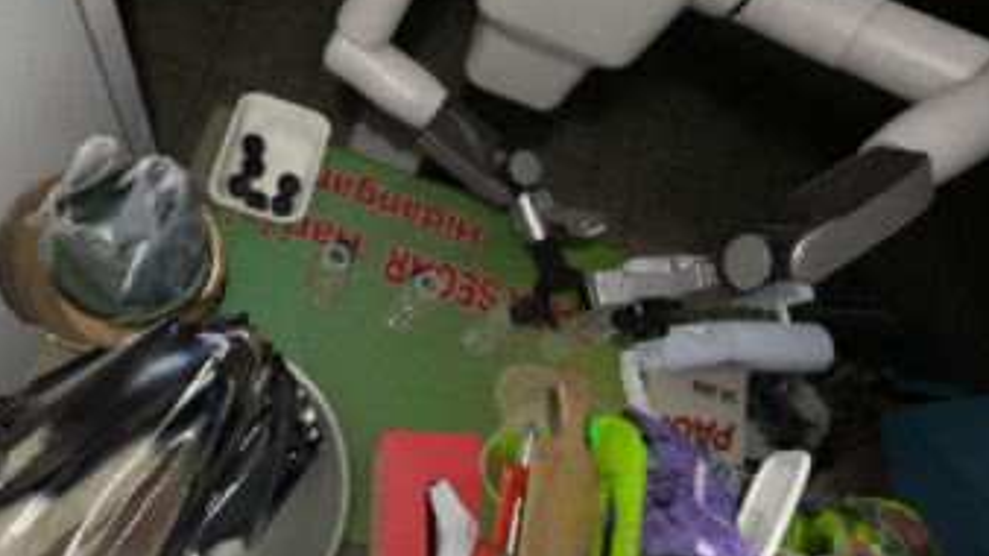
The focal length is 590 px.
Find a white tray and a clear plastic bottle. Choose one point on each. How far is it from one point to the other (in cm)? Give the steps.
White tray: at (305, 139), depth ≈ 108.2 cm
Clear plastic bottle: at (595, 326), depth ≈ 92.9 cm
Offset in the image plane ≈ 58.4 cm
Depth offset = 108.2 - 92.9 = 15.3 cm
Straight-line distance = √(offset in the image plane² + depth offset²) = √(58.4² + 15.3²) = 60.4 cm
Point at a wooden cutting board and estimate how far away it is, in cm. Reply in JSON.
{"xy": [563, 534], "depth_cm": 62.0}
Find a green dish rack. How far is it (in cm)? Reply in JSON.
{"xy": [615, 452], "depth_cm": 68.4}
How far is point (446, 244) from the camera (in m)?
1.103
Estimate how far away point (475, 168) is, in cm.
94.8
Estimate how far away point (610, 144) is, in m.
2.197
